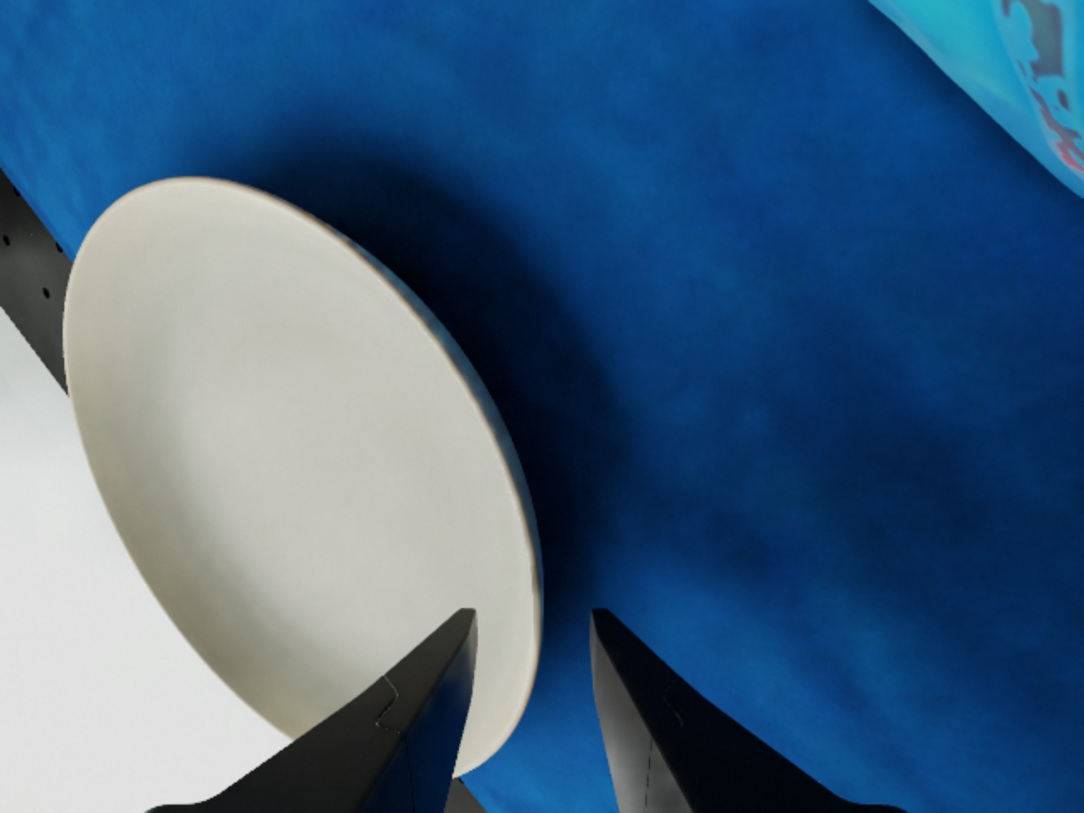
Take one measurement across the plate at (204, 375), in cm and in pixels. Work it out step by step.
True size ≈ 19.5 cm
Edge pixels: (123, 196), (494, 753)
Size in the image = √((494 - 123)² + (753 - 196)²) = 669 px
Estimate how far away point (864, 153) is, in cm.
11.0
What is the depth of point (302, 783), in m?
0.079
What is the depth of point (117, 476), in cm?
24.1
